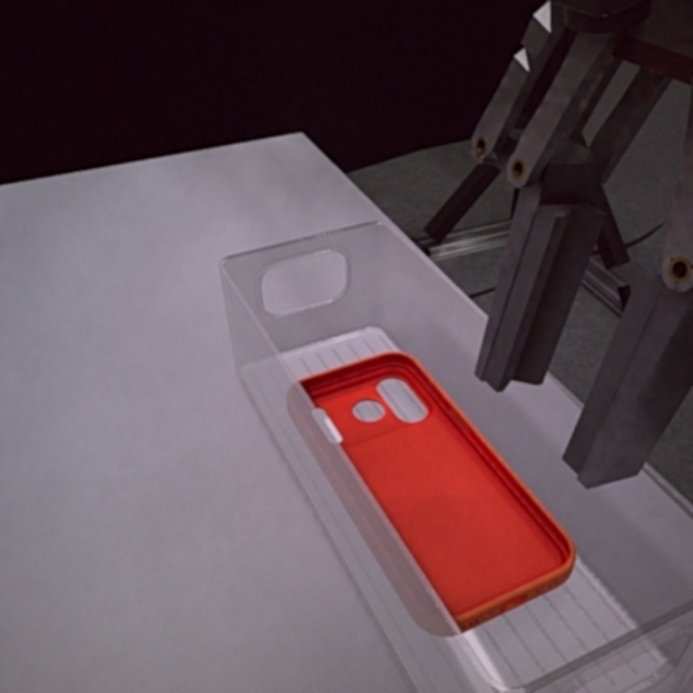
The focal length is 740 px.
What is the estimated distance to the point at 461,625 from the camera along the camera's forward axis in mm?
281

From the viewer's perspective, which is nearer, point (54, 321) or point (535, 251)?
point (535, 251)

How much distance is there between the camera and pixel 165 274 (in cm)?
50.7

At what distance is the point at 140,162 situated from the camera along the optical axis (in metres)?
0.652

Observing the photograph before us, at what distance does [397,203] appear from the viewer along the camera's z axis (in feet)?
6.562

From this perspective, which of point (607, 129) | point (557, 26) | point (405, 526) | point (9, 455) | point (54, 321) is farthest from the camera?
point (54, 321)

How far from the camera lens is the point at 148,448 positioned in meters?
0.376

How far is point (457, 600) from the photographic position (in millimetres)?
297

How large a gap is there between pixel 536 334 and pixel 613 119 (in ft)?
0.219

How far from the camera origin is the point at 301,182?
0.617m

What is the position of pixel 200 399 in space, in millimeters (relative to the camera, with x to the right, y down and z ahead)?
(-80, 29, 406)

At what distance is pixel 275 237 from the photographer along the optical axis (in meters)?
0.545

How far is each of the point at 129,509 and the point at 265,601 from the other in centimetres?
8.4

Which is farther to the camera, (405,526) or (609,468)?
(405,526)

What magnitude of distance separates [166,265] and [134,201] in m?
0.107

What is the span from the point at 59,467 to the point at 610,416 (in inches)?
10.87

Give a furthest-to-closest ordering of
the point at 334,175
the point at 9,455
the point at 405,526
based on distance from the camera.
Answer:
the point at 334,175, the point at 9,455, the point at 405,526

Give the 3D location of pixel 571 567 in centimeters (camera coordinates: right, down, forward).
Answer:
(9.0, 8.9, 29.9)

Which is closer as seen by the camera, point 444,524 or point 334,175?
point 444,524

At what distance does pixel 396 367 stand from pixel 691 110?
0.260m

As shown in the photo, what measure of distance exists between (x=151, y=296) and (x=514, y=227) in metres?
0.321

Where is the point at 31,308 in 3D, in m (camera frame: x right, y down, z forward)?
(-0.202, -0.025, 0.477)

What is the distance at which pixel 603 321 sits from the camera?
156.4 centimetres
